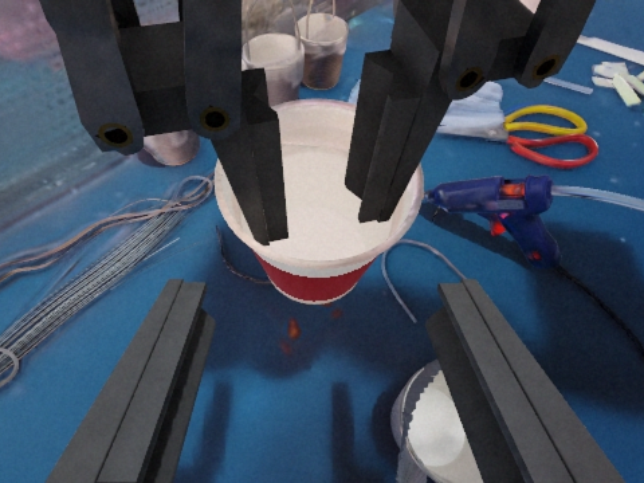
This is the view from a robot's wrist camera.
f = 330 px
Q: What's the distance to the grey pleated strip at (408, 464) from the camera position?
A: 19.4cm
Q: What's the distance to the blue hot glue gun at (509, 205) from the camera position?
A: 29.5cm
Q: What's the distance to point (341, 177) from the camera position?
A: 16.4cm
